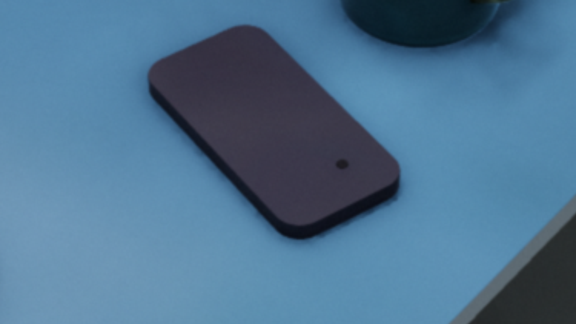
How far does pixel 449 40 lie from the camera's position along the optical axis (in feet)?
4.597

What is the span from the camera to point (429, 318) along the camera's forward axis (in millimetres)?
1248

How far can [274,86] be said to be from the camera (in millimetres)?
1363

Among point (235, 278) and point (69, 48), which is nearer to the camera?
point (235, 278)

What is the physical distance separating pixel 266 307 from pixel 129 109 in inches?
7.05

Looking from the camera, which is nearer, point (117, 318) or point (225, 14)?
point (117, 318)

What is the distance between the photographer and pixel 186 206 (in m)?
1.310

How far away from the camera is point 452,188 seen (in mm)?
1320

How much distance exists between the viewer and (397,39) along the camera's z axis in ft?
4.594

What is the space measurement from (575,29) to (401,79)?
11.7 cm

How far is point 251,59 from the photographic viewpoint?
1.381 m

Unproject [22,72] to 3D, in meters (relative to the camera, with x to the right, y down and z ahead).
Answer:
(-0.161, -0.054, 1.392)

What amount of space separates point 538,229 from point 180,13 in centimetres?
28.0

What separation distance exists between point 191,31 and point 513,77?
200 mm

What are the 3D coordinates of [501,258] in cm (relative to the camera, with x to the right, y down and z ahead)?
(11.9, 5.4, 128.0)

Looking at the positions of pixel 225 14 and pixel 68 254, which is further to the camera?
pixel 225 14

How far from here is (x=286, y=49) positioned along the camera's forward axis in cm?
140.6
